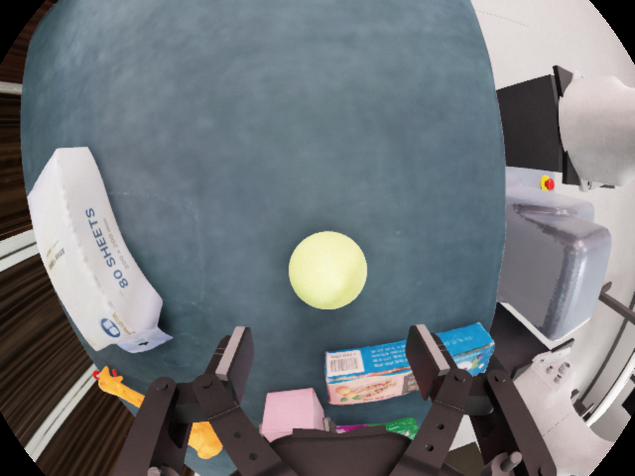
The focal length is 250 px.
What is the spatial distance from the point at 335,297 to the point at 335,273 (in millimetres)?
20

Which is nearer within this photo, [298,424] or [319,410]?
[298,424]

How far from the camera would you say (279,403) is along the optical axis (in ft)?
0.934

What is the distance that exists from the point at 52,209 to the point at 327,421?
416mm

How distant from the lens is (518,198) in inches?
17.15

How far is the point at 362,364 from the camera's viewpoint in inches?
9.89

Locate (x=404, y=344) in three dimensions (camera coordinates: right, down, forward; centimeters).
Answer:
(10.5, 12.9, 27.0)

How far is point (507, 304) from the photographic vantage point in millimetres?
1139

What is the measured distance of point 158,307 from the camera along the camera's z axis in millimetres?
248

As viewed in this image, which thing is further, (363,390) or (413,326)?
(363,390)

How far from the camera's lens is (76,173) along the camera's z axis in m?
0.175

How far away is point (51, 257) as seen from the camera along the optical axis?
164 mm

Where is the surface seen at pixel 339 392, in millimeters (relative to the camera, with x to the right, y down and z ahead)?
(25, 173, 242)

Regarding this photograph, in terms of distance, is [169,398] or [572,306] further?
[572,306]

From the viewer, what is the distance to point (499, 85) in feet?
2.620

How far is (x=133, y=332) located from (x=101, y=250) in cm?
9.4

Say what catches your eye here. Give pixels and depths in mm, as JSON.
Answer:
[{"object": "white rectangular pack", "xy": [83, 245], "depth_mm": 172}, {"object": "yellow ball", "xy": [314, 265], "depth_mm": 183}]

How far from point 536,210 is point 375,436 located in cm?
53.7
